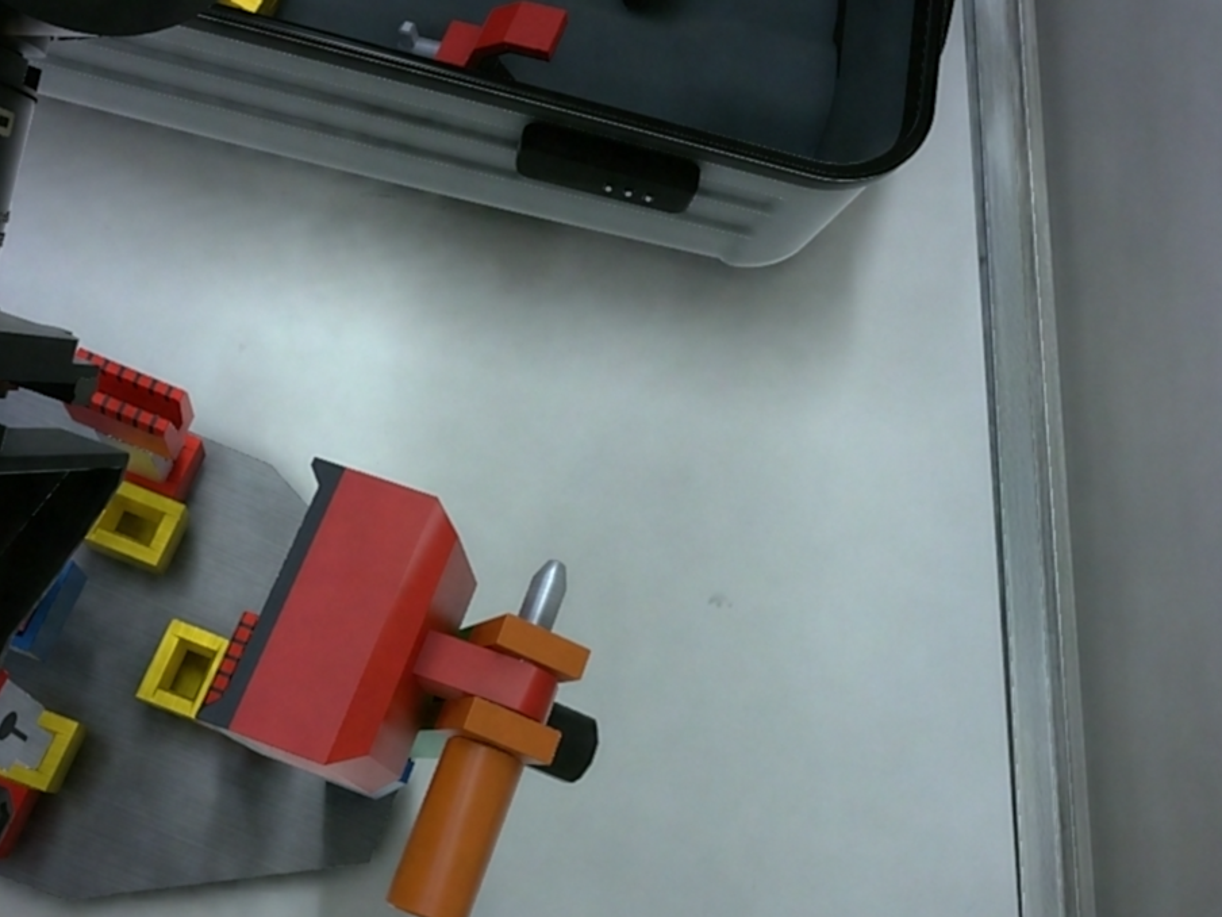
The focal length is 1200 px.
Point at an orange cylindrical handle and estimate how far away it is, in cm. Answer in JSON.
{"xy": [480, 783], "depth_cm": 24.2}
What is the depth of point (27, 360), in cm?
25.7
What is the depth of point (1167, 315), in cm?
59.9
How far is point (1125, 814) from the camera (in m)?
0.594
